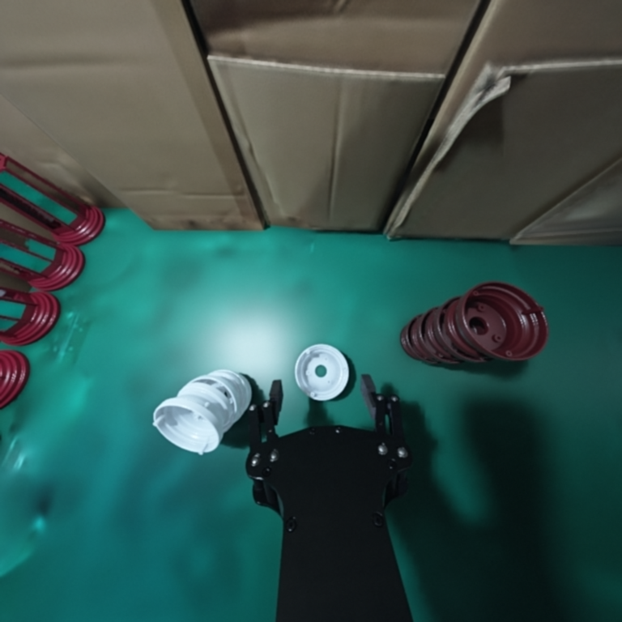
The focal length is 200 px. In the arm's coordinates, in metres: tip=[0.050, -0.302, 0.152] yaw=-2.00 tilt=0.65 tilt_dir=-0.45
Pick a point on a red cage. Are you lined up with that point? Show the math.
Red cage: pixel (21, 309)
Spot straight below the gripper: (319, 381)
Error right in the image ≈ -0.366 m
Error up in the image ≈ 0.110 m
Image right, in the arm's axes = (cos(yaw), sin(yaw)) = (cos(-2.00), sin(-2.00)) = (-0.416, -0.909)
Image up, in the arm's axes = (-sin(yaw), cos(yaw)) = (0.909, -0.416)
Move = error right × image right + error up × image up = -0.366 × (-0.416, -0.909) + 0.110 × (0.909, -0.416) = (0.252, 0.287) m
Goal = tip + move = (0.050, -0.302) + (0.252, 0.287) = (0.302, -0.015) m
Length of the move = √(0.252² + 0.287²) = 0.382 m
Lined up (within 0.02 m)? 0.382 ≥ 0.02, so no
